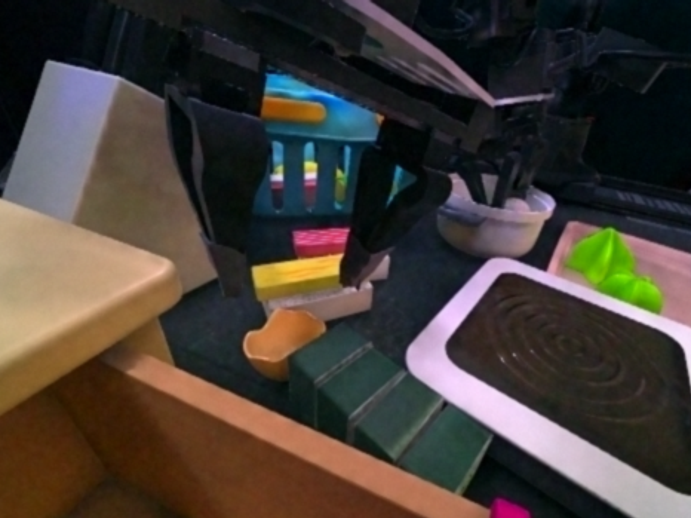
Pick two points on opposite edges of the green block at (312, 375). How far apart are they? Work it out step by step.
Actual size ≈ 4.8 cm
Edges: (293, 405), (347, 323)
Size in pixels = √((347 - 293)² + (405 - 323)²) = 98 px
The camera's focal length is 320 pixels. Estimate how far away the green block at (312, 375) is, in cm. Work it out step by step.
Distance = focal length · actual size / size in pixels = 320 · 4.8 / 98 = 15.7 cm
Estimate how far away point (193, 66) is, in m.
0.084
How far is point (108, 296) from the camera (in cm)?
6.6
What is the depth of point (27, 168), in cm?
17.6
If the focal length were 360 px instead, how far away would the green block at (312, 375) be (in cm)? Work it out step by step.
Distance = focal length · actual size / size in pixels = 360 · 4.8 / 98 = 17.6 cm
